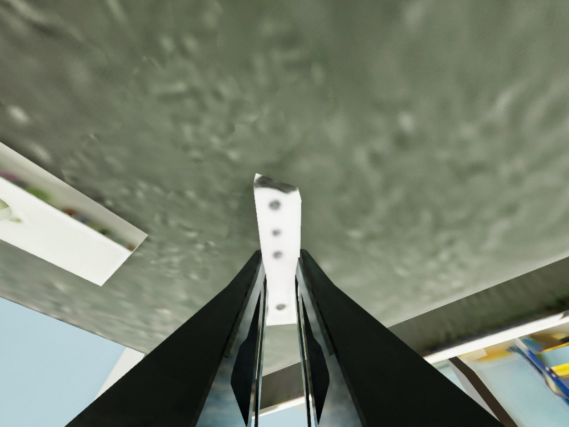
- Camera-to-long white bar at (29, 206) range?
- 8.5 cm
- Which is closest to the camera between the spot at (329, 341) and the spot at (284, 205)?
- the spot at (329, 341)
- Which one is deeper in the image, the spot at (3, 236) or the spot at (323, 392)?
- the spot at (3, 236)
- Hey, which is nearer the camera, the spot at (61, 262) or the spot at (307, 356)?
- the spot at (307, 356)
